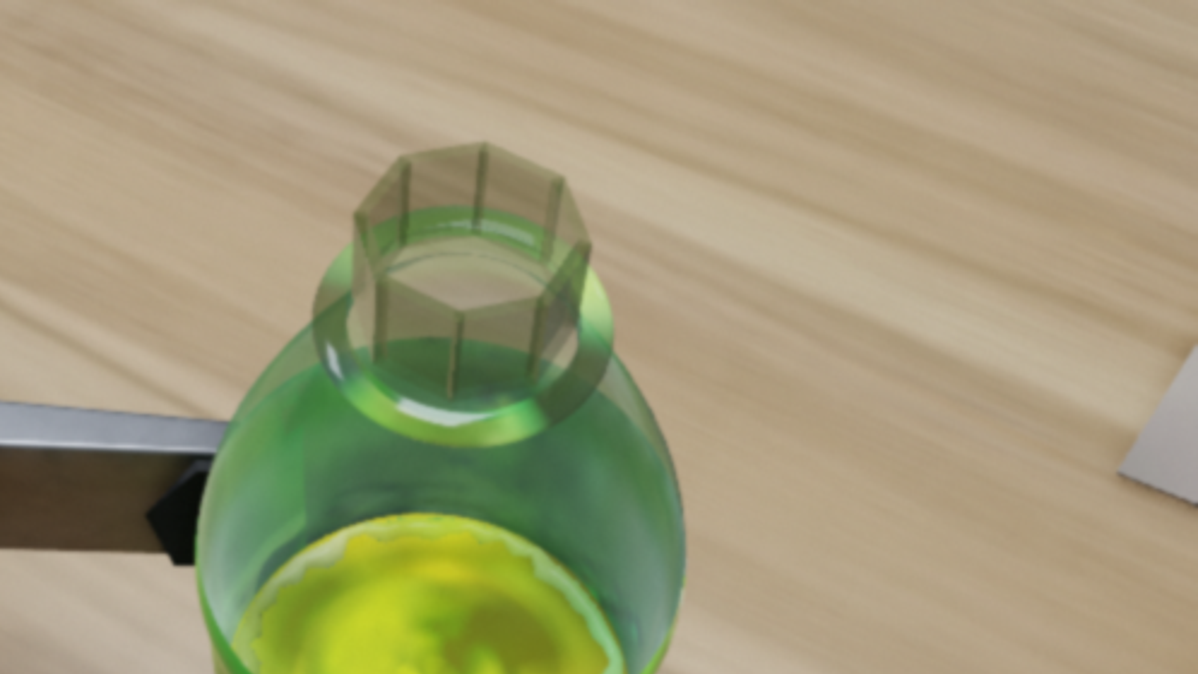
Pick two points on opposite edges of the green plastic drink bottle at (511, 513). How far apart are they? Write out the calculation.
Physical size ≈ 5.8 cm
Edges: (202, 498), (685, 523)
Size in the image = √((685 − 202)² + (523 − 498)²) = 484 px
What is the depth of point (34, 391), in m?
0.456
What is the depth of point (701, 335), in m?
0.472
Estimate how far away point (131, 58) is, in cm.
52.0
